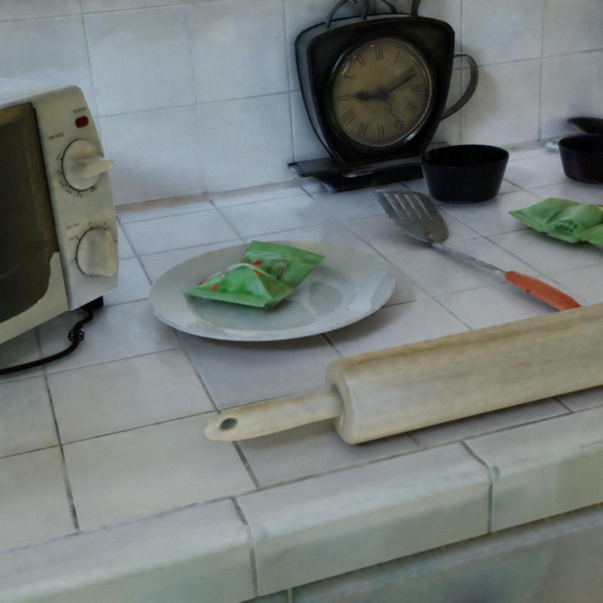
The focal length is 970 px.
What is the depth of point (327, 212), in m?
1.08
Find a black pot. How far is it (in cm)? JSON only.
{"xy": [456, 168], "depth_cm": 103.8}
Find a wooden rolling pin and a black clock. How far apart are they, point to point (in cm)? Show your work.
Wooden rolling pin: pixel (496, 381), depth ≈ 63.8 cm
Black clock: pixel (362, 119), depth ≈ 110.7 cm
Gap in the image plane ≈ 26.7 cm
Depth gap = 110.7 − 63.8 = 46.9 cm
Distance = √(gap in the image plane² + depth gap²) = √(26.7² + 46.9²) = 54.0 cm
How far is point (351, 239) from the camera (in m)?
0.99
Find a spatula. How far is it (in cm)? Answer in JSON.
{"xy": [418, 231], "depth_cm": 97.0}
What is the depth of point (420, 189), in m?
1.13
